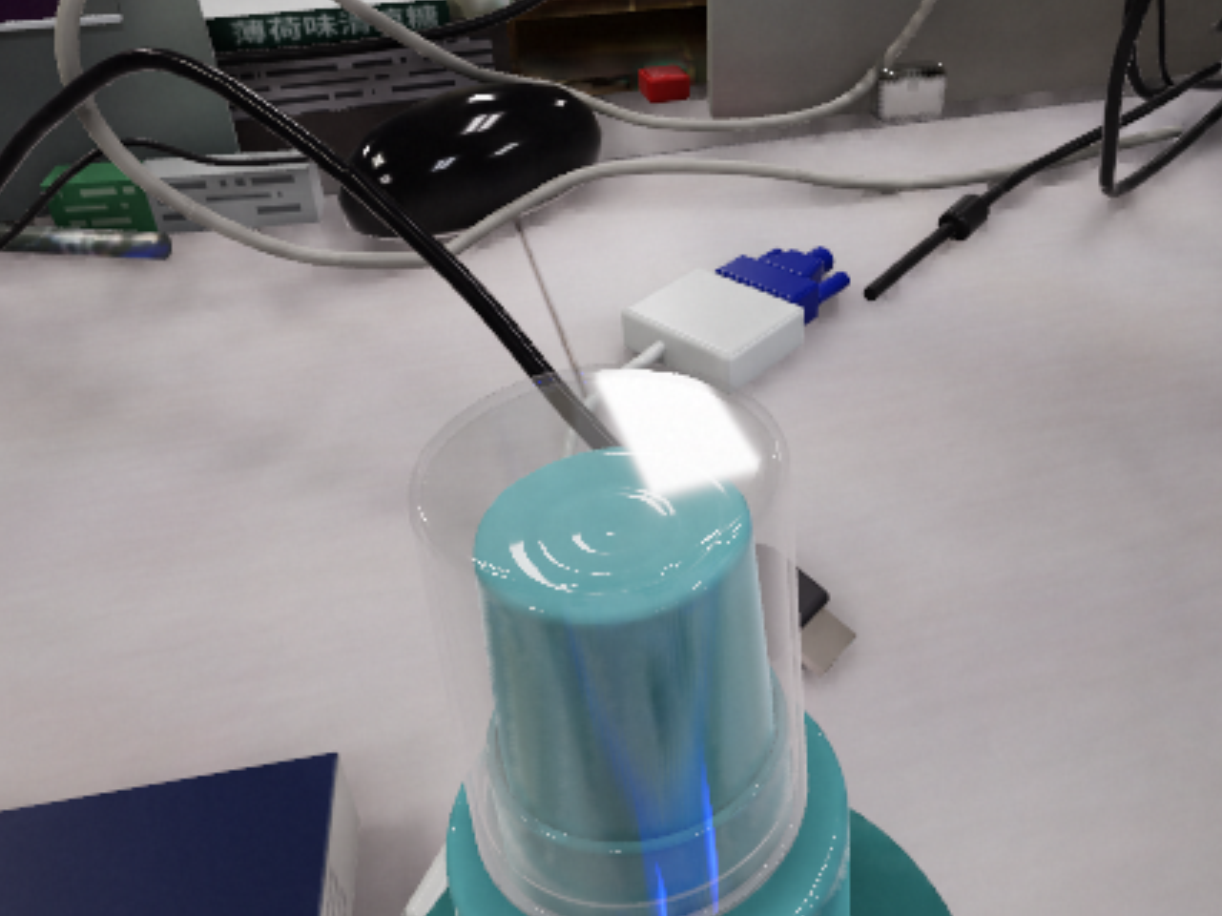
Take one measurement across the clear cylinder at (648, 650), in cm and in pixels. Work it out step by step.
Physical size ≈ 1.8 cm
Endpoints: (438, 662), (801, 643)
Apparent size = √((801 - 438)² + (662 - 643)²) = 363 px
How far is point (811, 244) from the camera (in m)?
0.420
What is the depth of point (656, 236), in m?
0.424
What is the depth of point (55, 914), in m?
0.173
